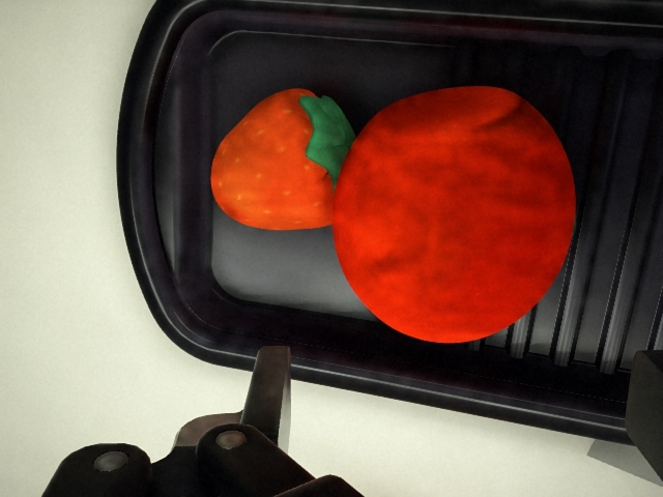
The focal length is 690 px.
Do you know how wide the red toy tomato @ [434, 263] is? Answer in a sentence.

A grasp on the red toy tomato @ [434, 263] requires a jaw opening of about 74 mm.

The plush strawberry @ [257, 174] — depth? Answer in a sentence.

From where the picture was taken, the plush strawberry @ [257, 174] is about 230 mm away.

